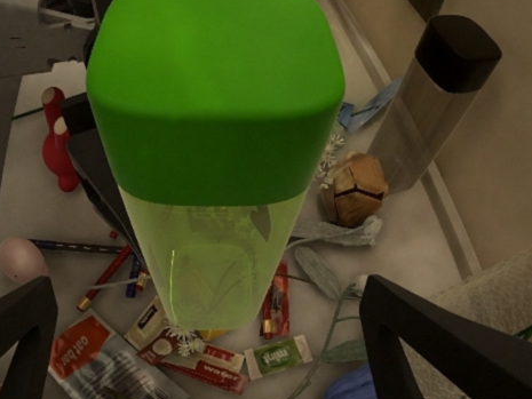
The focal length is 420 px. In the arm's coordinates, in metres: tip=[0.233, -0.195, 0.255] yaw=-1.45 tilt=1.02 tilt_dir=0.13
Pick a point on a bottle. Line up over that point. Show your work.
Bottle: pixel (429, 120)
Where the gripper would land: (208, 377)
Offset right in the image ≈ 0.183 m
Offset up in the image ≈ 0.176 m
Image right, in the arm's axes = (cos(yaw), sin(yaw)) = (cos(-1.45), sin(-1.45)) = (0.121, -0.993)
Image up, in the arm's axes = (-sin(yaw), cos(yaw)) = (0.993, 0.121)
Move = offset right * image right + offset up * image up = 0.183 * (0.121, -0.993) + 0.176 * (0.993, 0.121) = (0.197, -0.160) m
Goal = tip + move = (0.233, -0.195) + (0.197, -0.160) = (0.430, -0.355) m
Distance to move = sqrt(0.197^2 + (-0.160)^2) = 0.254 m
Lined up before the move (within 0.02 m)? 0.254 >= 0.02, so no
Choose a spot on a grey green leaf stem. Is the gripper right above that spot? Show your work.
Grey green leaf stem: pixel (300, 229)
Where the gripper would land: (208, 377)
Offset right in the image ≈ 0.084 m
Offset up in the image ≈ 0.132 m
Image right, in the arm's axes = (cos(yaw), sin(yaw)) = (cos(-1.45), sin(-1.45)) = (0.121, -0.993)
Image up, in the arm's axes = (-sin(yaw), cos(yaw)) = (0.993, 0.121)
Move = offset right * image right + offset up * image up = 0.084 * (0.121, -0.993) + 0.132 * (0.993, 0.121) = (0.141, -0.067) m
Goal = tip + move = (0.233, -0.195) + (0.141, -0.067) = (0.374, -0.262) m
Distance to move = sqrt(0.141^2 + (-0.067)^2) = 0.156 m
Lined up (within 0.02 m)? 0.156 >= 0.02, so no
